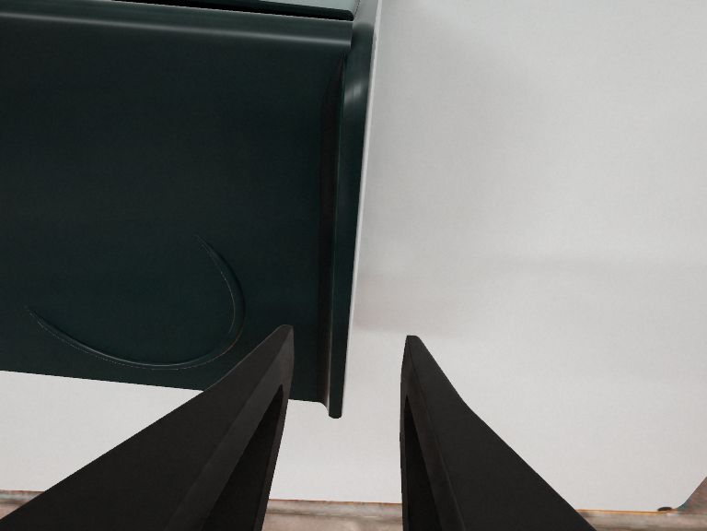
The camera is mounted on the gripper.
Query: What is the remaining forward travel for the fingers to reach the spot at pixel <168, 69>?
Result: Approx. 2 centimeters.
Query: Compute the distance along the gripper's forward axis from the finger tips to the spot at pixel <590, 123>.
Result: Approx. 10 centimeters.
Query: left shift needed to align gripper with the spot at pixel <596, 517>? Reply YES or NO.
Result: NO.
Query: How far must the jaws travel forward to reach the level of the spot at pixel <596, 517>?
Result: Approx. 13 centimeters.
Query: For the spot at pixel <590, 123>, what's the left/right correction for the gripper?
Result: Right 9 centimeters.
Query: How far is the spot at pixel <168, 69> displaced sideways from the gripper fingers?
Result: Left 4 centimeters.
